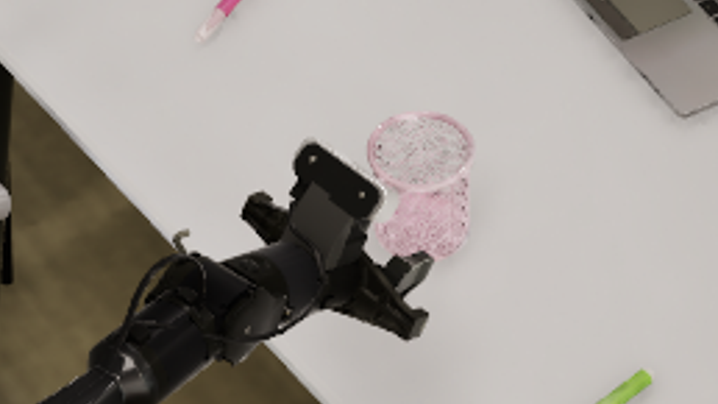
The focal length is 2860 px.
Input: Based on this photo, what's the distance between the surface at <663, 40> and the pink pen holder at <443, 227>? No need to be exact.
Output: 0.3 m.
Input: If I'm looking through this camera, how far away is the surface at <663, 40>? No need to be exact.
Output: 2.5 m.
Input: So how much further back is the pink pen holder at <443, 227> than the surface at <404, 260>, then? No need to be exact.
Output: 0.3 m.
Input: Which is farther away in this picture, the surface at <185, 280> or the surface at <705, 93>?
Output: The surface at <705, 93>.
